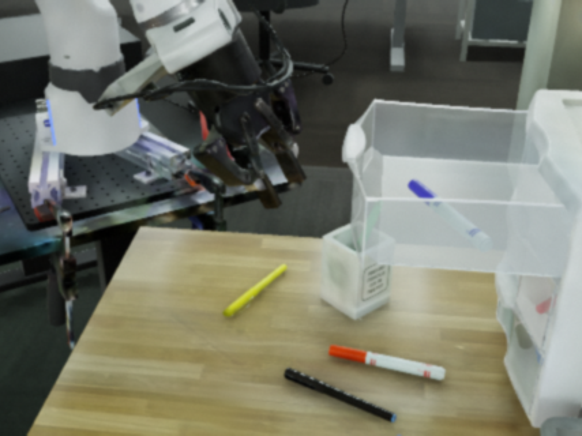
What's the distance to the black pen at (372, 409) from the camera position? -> It's about 87.4 centimeters away.
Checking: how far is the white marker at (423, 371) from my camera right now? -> Its depth is about 92.9 centimeters.
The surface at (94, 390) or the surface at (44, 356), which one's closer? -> It looks like the surface at (94, 390) is nearer.
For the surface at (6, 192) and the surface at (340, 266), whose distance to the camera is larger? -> It would be the surface at (6, 192).
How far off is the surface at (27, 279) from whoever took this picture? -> Around 232.4 centimeters.
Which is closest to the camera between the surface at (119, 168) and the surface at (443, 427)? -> The surface at (443, 427).
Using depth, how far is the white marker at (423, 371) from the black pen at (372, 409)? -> 9.0 centimeters or so.
